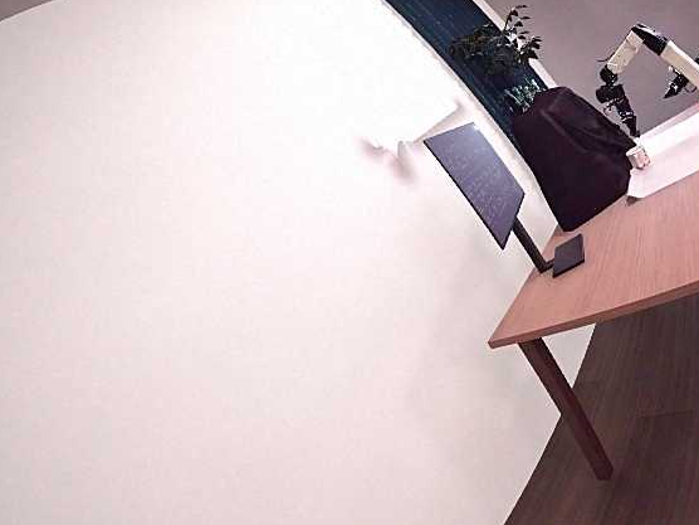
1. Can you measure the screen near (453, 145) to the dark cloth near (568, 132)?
Approx. 0.574 m.
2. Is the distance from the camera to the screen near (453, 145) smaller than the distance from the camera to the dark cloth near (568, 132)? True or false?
True.
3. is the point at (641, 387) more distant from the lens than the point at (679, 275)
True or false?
True.
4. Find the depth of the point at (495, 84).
Approx. 2.107 m.
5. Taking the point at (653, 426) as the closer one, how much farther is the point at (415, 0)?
Approx. 0.986 m.
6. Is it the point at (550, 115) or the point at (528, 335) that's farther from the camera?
The point at (550, 115).
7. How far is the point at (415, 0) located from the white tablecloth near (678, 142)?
Approx. 1.715 m.
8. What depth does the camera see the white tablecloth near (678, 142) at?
Approx. 1.055 m.
